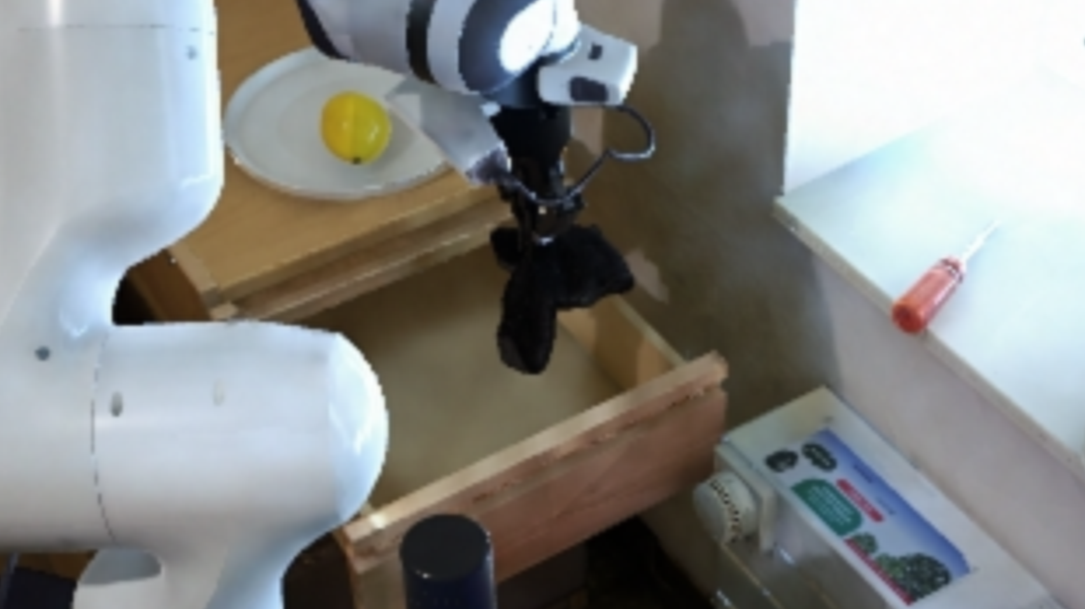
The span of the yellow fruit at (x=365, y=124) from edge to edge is 0.07 m.
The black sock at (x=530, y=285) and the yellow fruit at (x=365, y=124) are 0.26 m apart.
